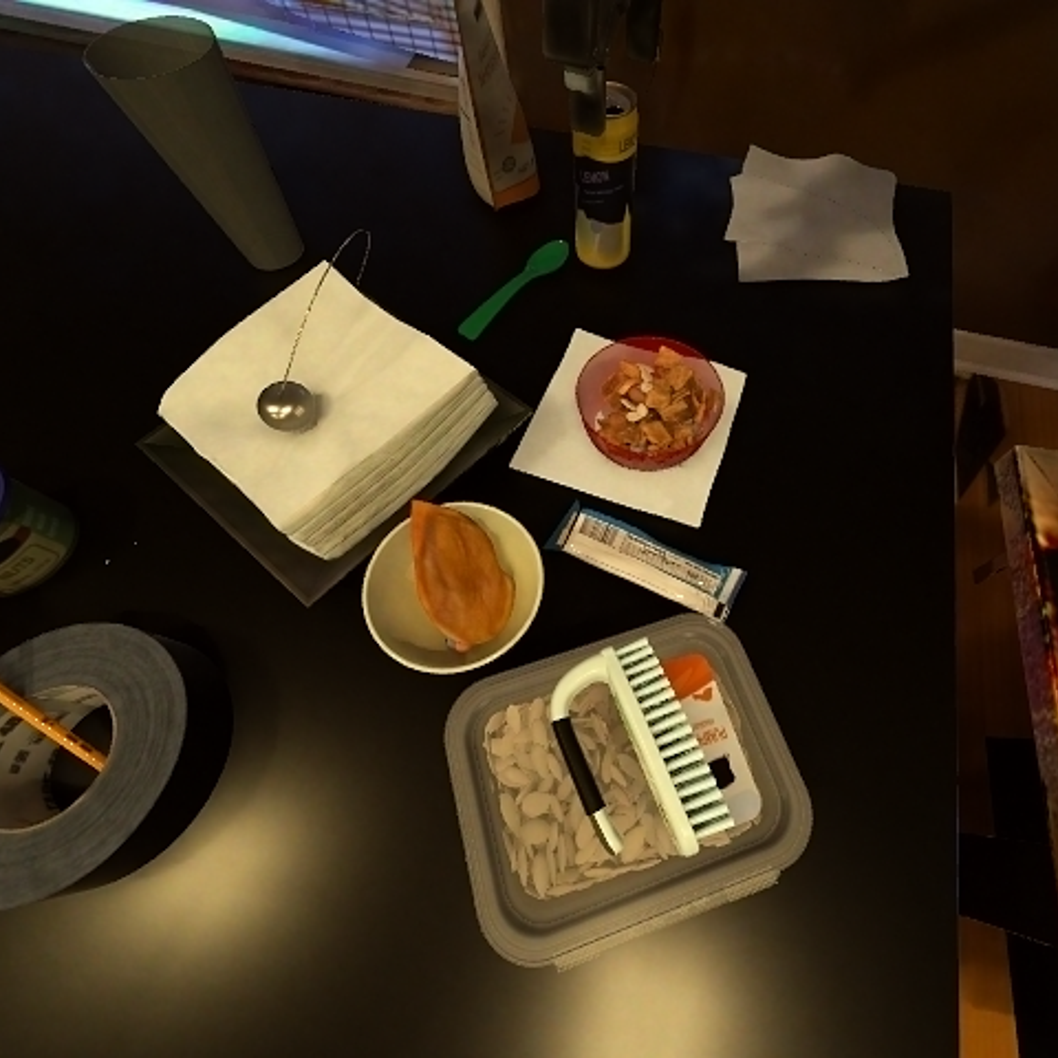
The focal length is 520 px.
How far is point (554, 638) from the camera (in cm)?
38.0
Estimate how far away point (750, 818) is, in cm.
27.3
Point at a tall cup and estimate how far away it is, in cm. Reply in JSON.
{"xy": [144, 56], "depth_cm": 42.9}
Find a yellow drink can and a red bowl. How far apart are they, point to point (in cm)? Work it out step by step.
Yellow drink can: at (607, 221), depth ~ 48.8 cm
Red bowl: at (598, 373), depth ~ 45.1 cm
Gap in the image plane ~ 15.4 cm
Depth gap = 48.8 - 45.1 = 3.7 cm
Distance = sqrt(gap in the image plane**2 + depth gap**2) = sqrt(15.4**2 + 3.7**2) = 15.8 cm
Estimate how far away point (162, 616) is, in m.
0.389
